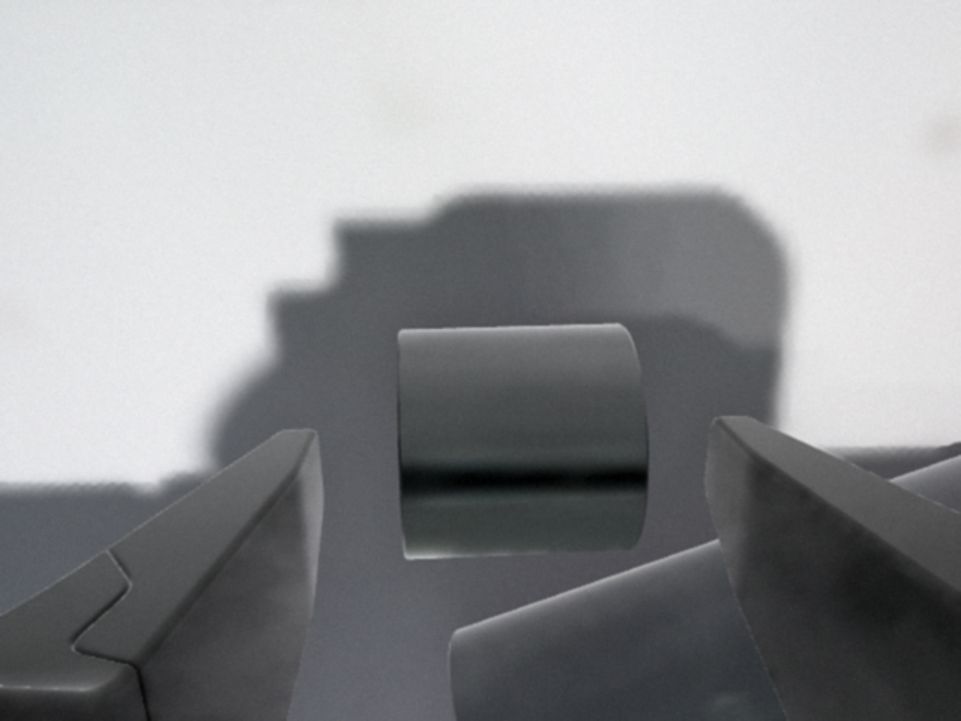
[request] How do I get my jaws over to the point at (912, 485)? Need all three directions.
[reply] 5.5 cm to the right; 0.9 cm down; 0.7 cm forward
[request] How much up or down, in gripper terms, separates the jaws' aim from the point at (710, 546)?
[reply] 2.0 cm down
[request] Based on this wrist cam shot, is the point at (710, 546) left of where the TCP is now?
[reply] Nope
[request] How should I move — left/right, up/down — so the gripper aims at the point at (472, 331)?
[reply] 0.5 cm to the left; 1.5 cm up
[request] Along the approach vector, what's the offset from the TCP to the point at (710, 546)?
[reply] ~1.1 cm
[request] Measured only along the gripper's pointing direction, how far away from the fingertips is the point at (472, 331)?
[reply] ~0.7 cm
